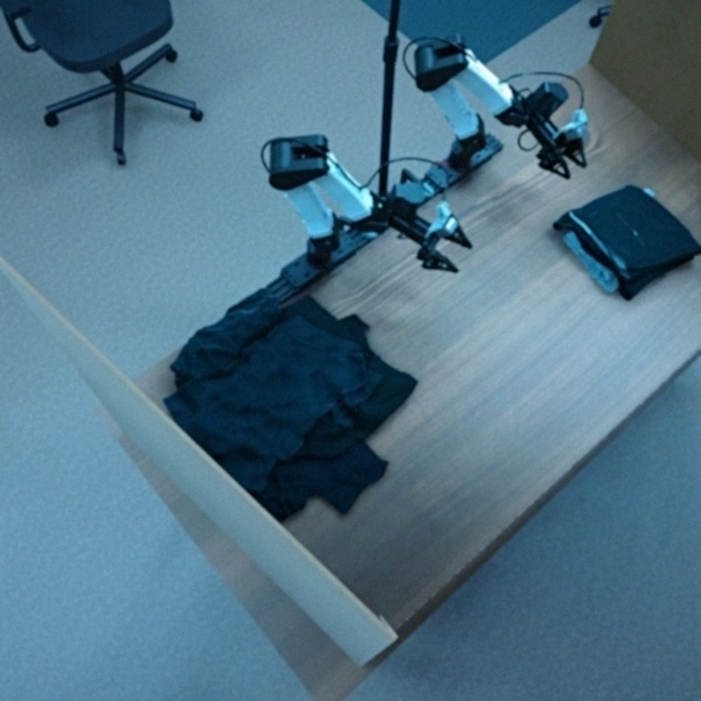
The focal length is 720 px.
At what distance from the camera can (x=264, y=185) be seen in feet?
9.42

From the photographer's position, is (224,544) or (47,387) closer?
(224,544)

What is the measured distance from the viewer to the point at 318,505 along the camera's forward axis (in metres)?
1.58

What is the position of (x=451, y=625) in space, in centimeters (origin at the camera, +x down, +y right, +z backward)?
(83.5, 30.6, -217.4)

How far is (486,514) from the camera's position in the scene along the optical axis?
1.58 m

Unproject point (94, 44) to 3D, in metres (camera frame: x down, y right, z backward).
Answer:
(-1.075, -0.899, -2.515)

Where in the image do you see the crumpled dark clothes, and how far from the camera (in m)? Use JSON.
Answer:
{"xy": [340, 479], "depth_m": 1.585}

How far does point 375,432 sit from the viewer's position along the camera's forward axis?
1.65 meters

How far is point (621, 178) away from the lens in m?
2.00

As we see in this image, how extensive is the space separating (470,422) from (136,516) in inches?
47.04

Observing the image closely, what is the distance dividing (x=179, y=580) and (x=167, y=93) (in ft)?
6.28

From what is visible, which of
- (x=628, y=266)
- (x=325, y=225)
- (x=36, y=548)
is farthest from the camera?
(x=36, y=548)

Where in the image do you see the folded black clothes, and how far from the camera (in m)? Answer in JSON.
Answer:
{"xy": [611, 222], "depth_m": 1.855}

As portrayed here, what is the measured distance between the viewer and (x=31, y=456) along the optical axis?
7.725 ft

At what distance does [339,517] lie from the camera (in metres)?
1.56

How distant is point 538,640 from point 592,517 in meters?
0.43

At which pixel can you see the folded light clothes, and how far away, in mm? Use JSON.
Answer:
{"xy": [610, 283], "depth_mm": 1833}

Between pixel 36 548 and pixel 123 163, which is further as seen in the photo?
pixel 123 163

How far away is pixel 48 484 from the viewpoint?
231.7 centimetres

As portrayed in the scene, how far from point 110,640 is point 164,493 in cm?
82.9
